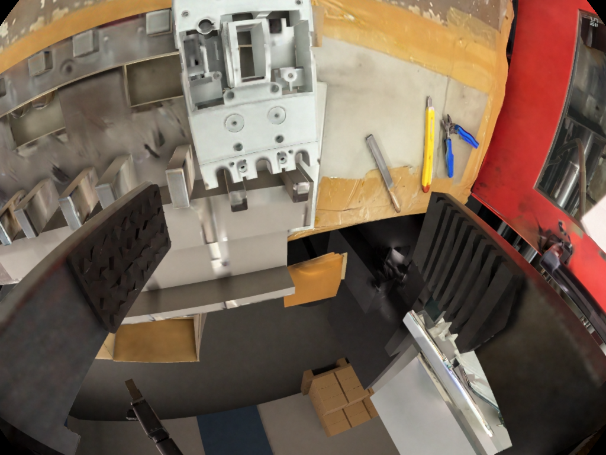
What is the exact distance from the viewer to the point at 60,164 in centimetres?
14.0

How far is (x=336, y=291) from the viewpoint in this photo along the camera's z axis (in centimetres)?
95.2

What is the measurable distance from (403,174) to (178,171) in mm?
296

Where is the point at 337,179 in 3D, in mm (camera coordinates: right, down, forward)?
(41, -58, 300)

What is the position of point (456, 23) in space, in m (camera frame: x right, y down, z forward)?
(0.207, -0.275, 0.212)

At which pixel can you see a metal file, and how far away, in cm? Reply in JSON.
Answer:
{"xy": [372, 147], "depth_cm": 28.0}

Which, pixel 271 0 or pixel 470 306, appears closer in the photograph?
pixel 470 306

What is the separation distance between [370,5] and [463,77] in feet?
0.582

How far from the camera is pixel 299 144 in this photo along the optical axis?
0.487 ft

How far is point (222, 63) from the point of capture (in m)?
0.127

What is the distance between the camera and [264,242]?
0.275 meters

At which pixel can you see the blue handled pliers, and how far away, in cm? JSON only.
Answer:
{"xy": [450, 160], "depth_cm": 33.4}

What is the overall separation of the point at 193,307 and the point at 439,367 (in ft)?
2.370

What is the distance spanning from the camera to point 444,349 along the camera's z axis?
66.8cm

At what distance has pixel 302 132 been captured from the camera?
14.5 centimetres

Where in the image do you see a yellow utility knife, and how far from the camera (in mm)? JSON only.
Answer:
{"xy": [428, 173], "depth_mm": 335}

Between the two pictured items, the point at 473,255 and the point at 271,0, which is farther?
the point at 271,0

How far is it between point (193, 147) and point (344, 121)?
160 mm

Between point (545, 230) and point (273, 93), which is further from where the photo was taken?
point (545, 230)

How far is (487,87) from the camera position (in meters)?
0.279
